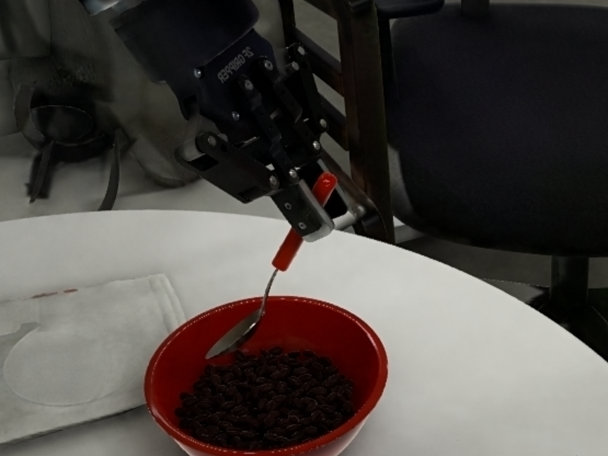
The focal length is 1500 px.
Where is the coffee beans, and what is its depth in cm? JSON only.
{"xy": [251, 368], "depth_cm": 105.2}
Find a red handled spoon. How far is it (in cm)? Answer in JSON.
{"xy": [226, 346], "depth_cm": 98.1}
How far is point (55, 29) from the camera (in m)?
1.643
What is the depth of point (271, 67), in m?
0.877
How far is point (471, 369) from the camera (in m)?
1.095
